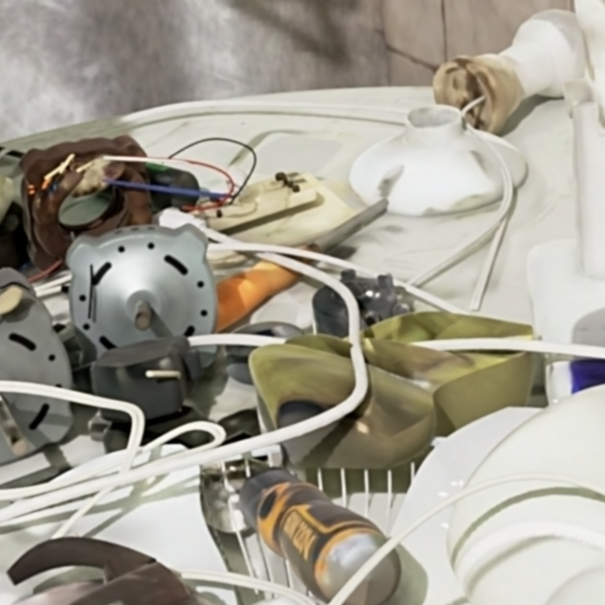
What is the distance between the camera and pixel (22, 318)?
The camera sees pixel (22, 318) at a depth of 101.2 cm.

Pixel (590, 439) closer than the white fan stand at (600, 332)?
Yes

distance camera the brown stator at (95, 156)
In camera coordinates, the brown stator at (95, 156) has a depth of 120.1 cm.

